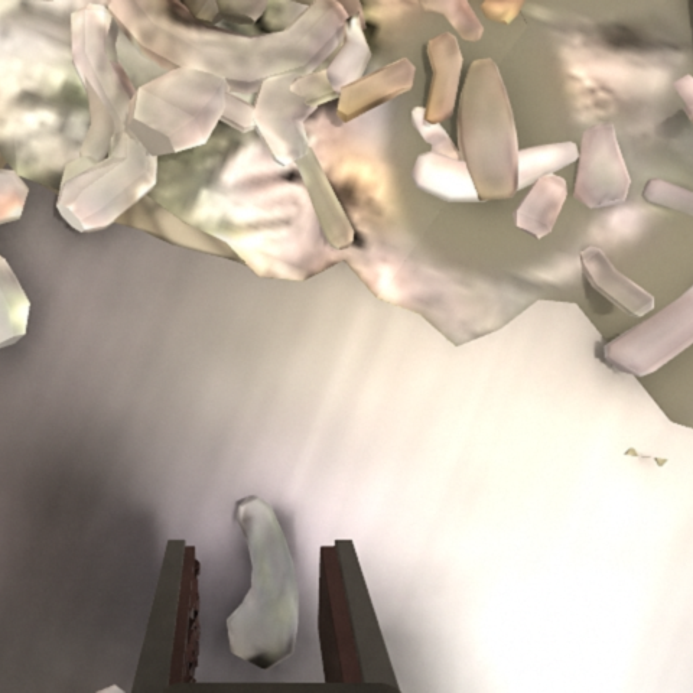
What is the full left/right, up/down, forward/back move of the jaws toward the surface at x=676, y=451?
right: 10.0 cm, up: 1.3 cm, forward: 4.0 cm
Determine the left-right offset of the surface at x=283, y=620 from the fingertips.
right: 0.6 cm
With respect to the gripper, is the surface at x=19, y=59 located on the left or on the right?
left
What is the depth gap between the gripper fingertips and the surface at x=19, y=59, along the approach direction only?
7.1 cm
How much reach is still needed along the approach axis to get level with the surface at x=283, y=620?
1.9 cm
